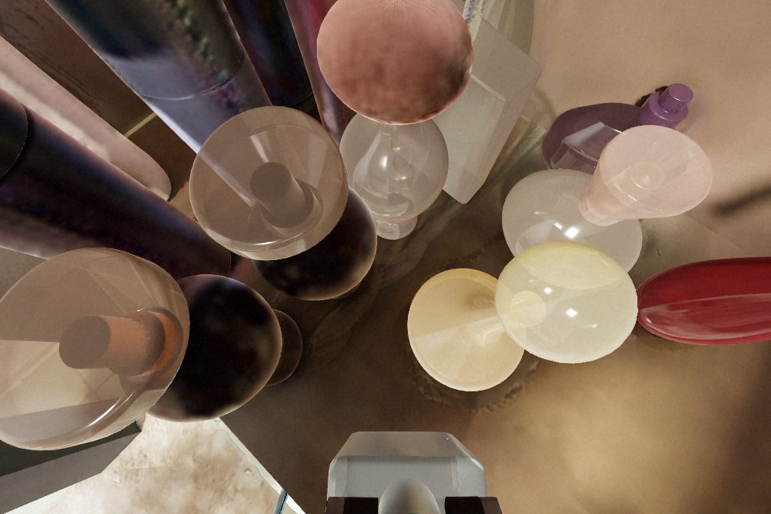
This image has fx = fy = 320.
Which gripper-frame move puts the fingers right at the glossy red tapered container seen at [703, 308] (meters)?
Right: 0.155 meters; up: 0.028 meters; forward: 0.076 meters
